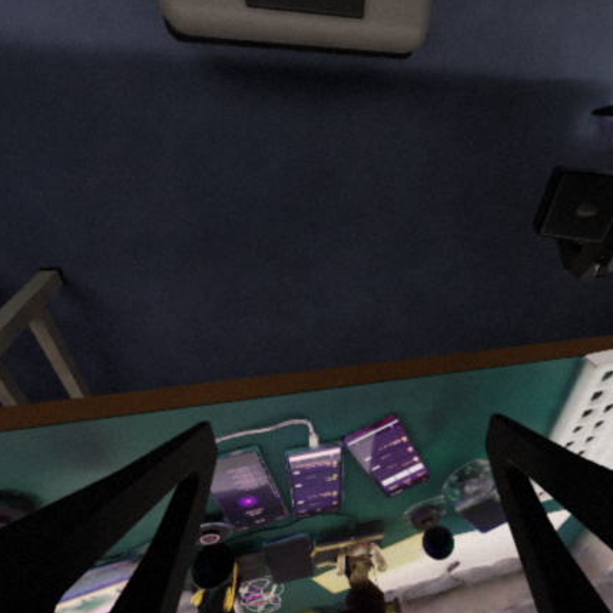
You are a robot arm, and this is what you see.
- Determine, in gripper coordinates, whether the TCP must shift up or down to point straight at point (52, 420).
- Down.
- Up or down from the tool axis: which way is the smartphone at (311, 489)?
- Down.
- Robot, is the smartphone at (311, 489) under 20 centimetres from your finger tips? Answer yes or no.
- No.
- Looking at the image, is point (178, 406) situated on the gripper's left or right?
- Left.
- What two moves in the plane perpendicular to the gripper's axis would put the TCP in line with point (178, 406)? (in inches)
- Left: 6.6 inches, then down: 5.5 inches.
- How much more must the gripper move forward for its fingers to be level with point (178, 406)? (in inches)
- 7.5 inches.
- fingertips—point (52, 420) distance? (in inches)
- 13.8 inches.
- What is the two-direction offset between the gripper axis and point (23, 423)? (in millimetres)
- Left: 299 millimetres, then down: 137 millimetres.
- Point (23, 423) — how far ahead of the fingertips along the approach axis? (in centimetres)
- 16.5 centimetres.
